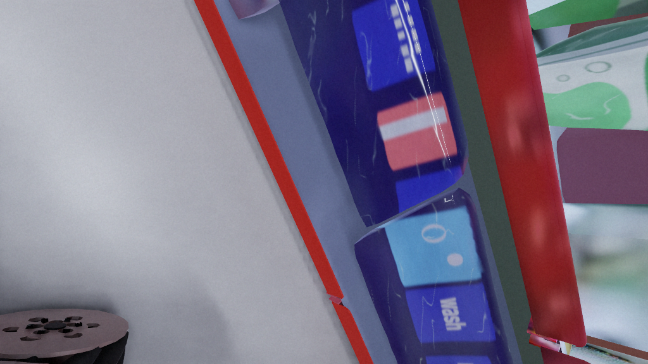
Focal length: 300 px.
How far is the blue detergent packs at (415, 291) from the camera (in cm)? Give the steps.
Actual size ≈ 19.8 cm
Opposite edges: (373, 302), (490, 274)
Size in pixels = √((490 - 373)² + (302 - 274)²) = 120 px
Depth = focal length × actual size / size in pixels = 300 × 19.8 / 120 = 49.5 cm
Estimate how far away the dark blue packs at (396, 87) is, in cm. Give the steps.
Actual size ≈ 16.7 cm
Opposite edges: (321, 114), (449, 69)
Size in pixels = √((449 - 321)² + (114 - 69)²) = 136 px
Depth = focal length × actual size / size in pixels = 300 × 16.7 / 136 = 36.8 cm
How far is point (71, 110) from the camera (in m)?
0.40
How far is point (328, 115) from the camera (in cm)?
38.9
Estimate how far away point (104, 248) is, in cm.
41.6
